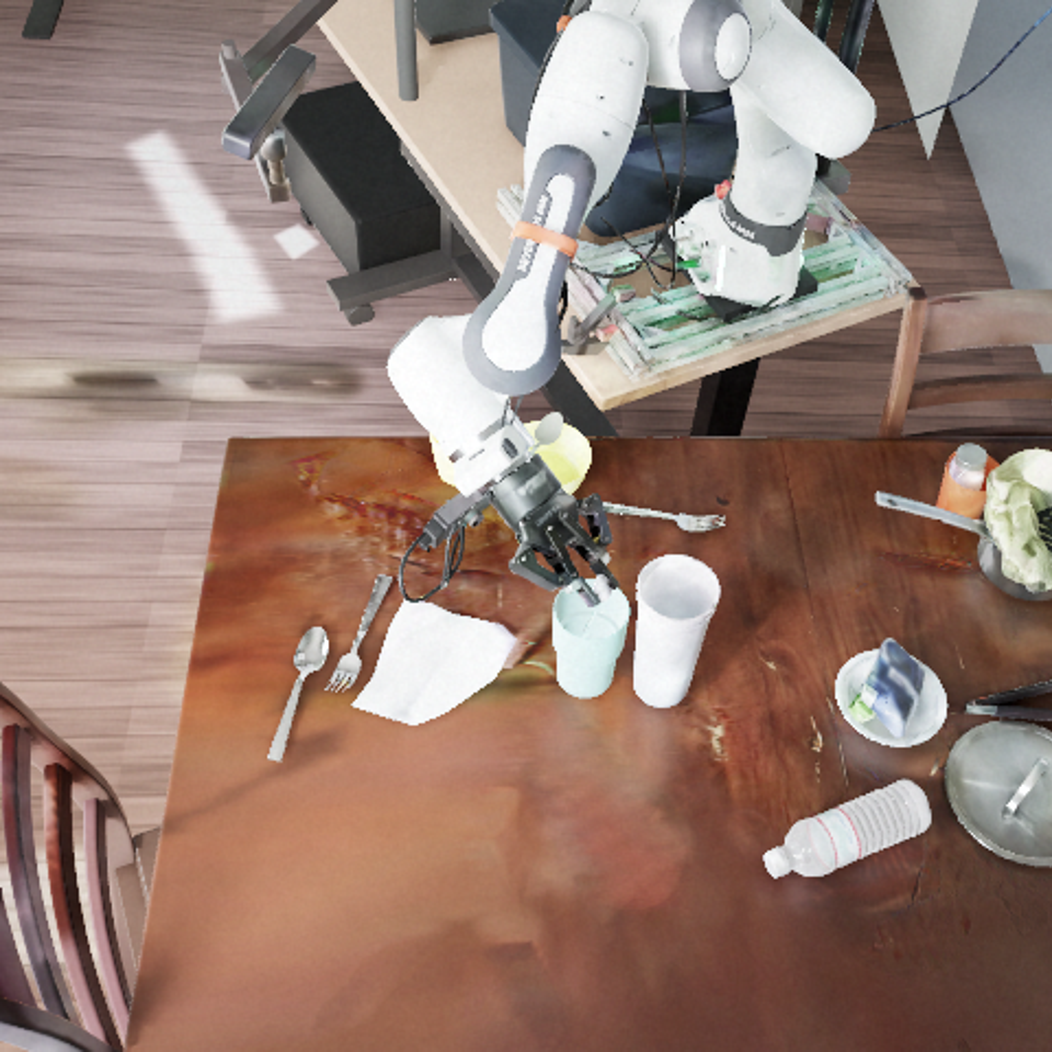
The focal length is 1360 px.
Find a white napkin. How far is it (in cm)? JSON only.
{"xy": [441, 676], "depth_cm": 162.8}
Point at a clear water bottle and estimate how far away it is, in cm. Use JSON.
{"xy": [860, 829], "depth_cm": 150.3}
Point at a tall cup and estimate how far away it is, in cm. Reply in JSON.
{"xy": [669, 605], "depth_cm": 159.8}
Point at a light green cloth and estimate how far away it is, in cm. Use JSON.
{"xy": [1009, 483], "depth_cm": 180.4}
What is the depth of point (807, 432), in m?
3.014
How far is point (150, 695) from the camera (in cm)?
240.0
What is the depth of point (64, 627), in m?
2.463
